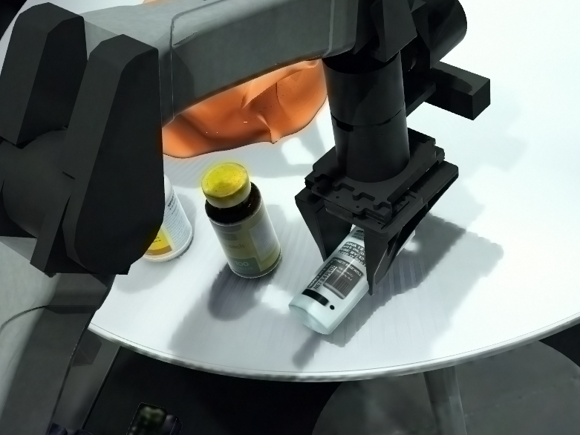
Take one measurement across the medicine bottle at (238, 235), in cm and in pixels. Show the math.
Real span ≈ 4.9 cm
Edges: (219, 243), (271, 222)
Span in pixels = √((271 − 219)² + (243 − 222)²) = 56 px
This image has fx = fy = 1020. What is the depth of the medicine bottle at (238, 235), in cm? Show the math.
Distance = focal length × real span ÷ span in pixels = 1020 × 4.9 ÷ 56 = 89.2 cm
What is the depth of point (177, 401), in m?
2.156
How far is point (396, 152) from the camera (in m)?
0.773
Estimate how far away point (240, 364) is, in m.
0.860
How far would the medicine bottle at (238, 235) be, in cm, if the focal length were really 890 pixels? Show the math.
Distance = focal length × real span ÷ span in pixels = 890 × 4.9 ÷ 56 = 77.9 cm
